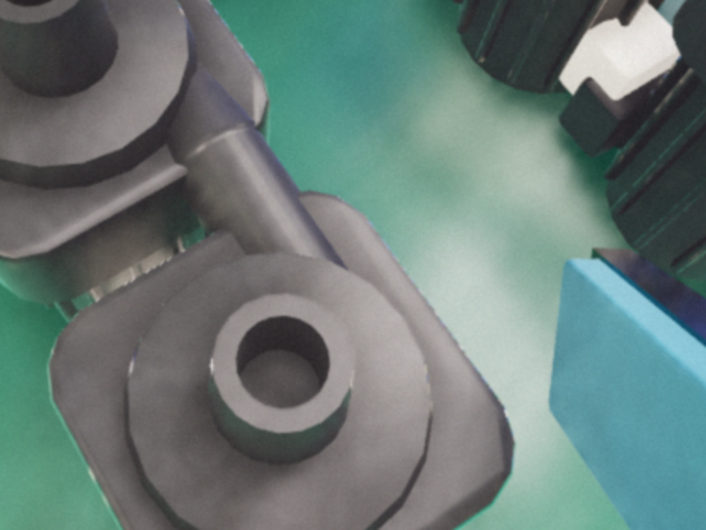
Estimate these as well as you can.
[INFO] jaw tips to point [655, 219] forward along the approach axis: 7cm
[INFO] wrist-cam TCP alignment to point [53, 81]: 2cm to the left / 2cm up
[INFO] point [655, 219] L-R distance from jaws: 7cm to the right
